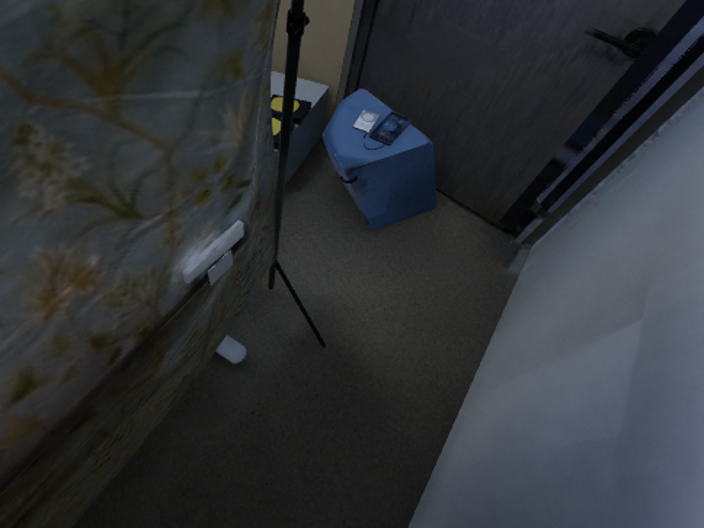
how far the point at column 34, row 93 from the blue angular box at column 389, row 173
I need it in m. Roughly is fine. 1.3 m
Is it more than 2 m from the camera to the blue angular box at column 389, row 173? no
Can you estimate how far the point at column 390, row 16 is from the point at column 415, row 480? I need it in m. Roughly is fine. 1.7 m
